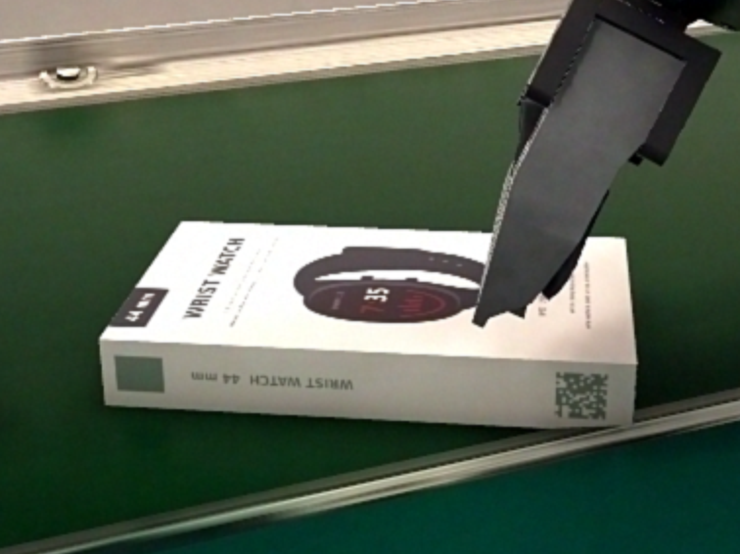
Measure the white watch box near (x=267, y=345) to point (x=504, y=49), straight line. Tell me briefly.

435 mm

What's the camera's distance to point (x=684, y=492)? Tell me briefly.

Roughly 383 mm from the viewpoint.

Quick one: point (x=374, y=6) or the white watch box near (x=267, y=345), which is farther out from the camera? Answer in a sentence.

Point (x=374, y=6) is deeper.

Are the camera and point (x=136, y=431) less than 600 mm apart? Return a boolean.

true

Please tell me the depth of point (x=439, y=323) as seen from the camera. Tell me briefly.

Approximately 435 mm.

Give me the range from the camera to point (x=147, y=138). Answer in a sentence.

The camera is 682 mm from point (x=147, y=138).

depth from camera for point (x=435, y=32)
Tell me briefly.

824 mm from the camera.

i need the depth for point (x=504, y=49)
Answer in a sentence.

The depth is 815 mm.

